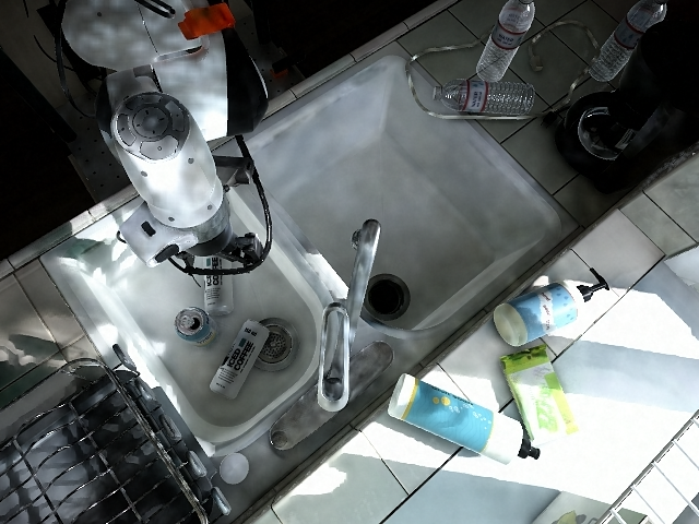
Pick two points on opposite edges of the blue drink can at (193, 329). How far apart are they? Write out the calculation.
Actual span ~ 6.3 cm
Edge pixels: (184, 339), (208, 315)
Span in the image = sqrt((208 - 184)**2 + (339 - 315)**2) = 34 px
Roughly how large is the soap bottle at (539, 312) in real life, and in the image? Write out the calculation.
Actual span ~ 13.0 cm
Edge pixels: (498, 330), (581, 294)
Span in the image = sqrt((581 - 498)**2 + (330 - 294)**2) = 90 px
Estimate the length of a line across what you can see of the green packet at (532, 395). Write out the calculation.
Actual span ~ 7.1 cm
Edge pixels: (516, 402), (560, 386)
Span in the image = sqrt((560 - 516)**2 + (402 - 386)**2) = 47 px
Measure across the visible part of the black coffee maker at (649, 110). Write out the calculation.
Actual span ~ 15.6 cm
Edge pixels: (619, 81), (689, 147)
Span in the image = sqrt((689 - 619)**2 + (147 - 81)**2) = 96 px
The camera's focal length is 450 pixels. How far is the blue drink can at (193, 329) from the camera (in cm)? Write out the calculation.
Distance from the camera = focal length * actual span / span in the image = 450 * 6.3 / 34 = 83.4 cm
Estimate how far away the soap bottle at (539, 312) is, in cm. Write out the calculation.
Distance from the camera = focal length * actual span / span in the image = 450 * 13.0 / 90 = 65.0 cm
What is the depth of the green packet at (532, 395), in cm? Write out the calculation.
Distance from the camera = focal length * actual span / span in the image = 450 * 7.1 / 47 = 68.0 cm
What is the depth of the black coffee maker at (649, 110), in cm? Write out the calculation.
Distance from the camera = focal length * actual span / span in the image = 450 * 15.6 / 96 = 73.1 cm
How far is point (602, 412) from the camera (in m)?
0.671
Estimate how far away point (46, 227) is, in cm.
176.2
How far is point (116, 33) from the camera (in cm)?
69.7
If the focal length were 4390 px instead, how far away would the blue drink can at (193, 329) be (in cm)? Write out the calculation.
Distance from the camera = focal length * actual span / span in the image = 4390 * 6.3 / 34 = 813.4 cm
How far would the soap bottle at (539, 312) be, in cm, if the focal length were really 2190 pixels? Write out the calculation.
Distance from the camera = focal length * actual span / span in the image = 2190 * 13.0 / 90 = 316.3 cm
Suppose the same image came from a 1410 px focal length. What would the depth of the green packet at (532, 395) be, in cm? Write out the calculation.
Distance from the camera = focal length * actual span / span in the image = 1410 * 7.1 / 47 = 213.0 cm
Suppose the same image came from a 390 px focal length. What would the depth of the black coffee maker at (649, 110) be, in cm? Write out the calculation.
Distance from the camera = focal length * actual span / span in the image = 390 * 15.6 / 96 = 63.4 cm
